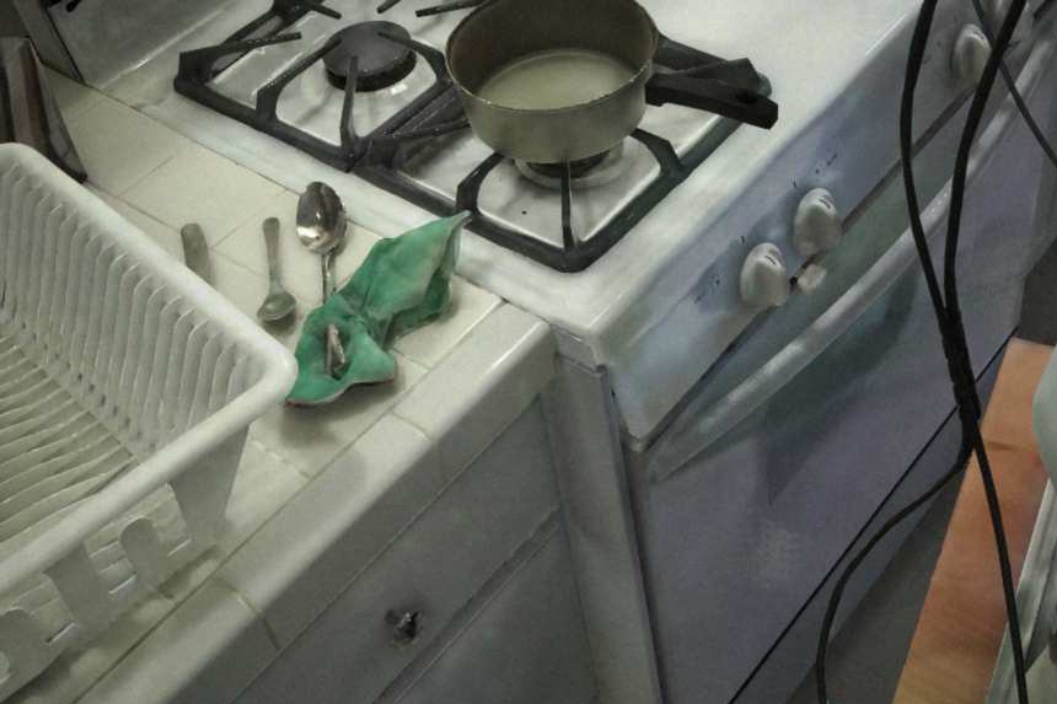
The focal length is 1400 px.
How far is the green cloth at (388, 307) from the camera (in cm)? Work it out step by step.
Physical size ≈ 17.4 cm
Edges: (293, 407), (463, 229)
Size in the image = √((463 - 293)² + (407 - 229)²) = 246 px
Distance from the camera = focal length × physical size / size in the image = 1400 × 17.4 / 246 = 99.0 cm
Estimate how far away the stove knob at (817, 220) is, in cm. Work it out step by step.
Physical size ≈ 3.8 cm
Edges: (792, 226), (839, 215)
Size in the image = √((839 - 792)² + (226 - 215)²) = 48 px
Distance from the camera = focal length × physical size / size in the image = 1400 × 3.8 / 48 = 110.8 cm
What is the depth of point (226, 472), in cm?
82.9
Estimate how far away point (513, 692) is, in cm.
119.6
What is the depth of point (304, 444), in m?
0.916
